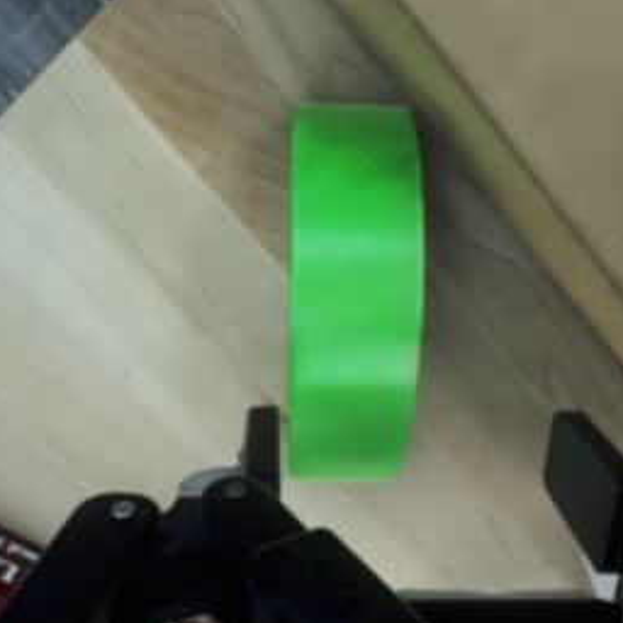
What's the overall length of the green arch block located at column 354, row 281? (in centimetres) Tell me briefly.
Around 12.9cm, longest side.
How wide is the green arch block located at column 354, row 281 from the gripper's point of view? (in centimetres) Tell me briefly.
Somewhere near 4.0cm.
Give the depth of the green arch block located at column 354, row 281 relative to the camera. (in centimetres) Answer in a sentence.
I'd say 20.2cm.
